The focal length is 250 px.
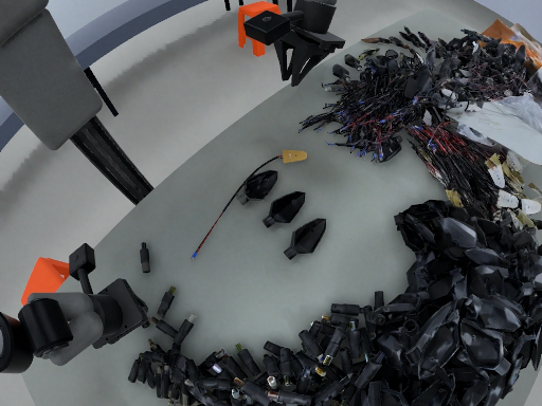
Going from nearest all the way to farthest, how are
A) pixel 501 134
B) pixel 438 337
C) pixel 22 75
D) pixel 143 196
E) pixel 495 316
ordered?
pixel 495 316
pixel 438 337
pixel 22 75
pixel 501 134
pixel 143 196

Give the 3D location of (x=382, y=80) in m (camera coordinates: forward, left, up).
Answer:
(0.534, -0.278, 0.305)

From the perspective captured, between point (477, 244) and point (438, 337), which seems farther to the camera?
point (477, 244)

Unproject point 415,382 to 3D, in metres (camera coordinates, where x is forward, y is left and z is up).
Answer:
(0.224, -0.183, -0.227)

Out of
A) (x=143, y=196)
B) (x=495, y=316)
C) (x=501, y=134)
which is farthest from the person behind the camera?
(x=143, y=196)

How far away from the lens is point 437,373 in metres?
0.19

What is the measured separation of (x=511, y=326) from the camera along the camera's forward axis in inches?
6.80

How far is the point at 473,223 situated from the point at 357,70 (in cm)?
51.1

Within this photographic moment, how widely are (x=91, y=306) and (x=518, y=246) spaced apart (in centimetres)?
64.4

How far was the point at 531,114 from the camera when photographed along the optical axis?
0.38 metres

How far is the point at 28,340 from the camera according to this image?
13.9 cm

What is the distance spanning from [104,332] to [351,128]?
1.890 ft

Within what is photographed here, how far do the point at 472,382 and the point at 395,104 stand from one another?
554 mm

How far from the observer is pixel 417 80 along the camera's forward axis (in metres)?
0.45

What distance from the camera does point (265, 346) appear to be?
12.91 inches

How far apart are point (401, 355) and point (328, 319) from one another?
0.12 m

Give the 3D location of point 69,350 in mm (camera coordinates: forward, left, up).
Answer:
(169, 209, -153)

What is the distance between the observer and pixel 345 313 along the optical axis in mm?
343

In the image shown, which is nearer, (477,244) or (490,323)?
(490,323)

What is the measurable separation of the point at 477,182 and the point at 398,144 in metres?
0.19

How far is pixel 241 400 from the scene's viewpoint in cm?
26.8

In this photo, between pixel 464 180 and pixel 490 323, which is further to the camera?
pixel 464 180

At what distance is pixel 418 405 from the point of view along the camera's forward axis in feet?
0.68
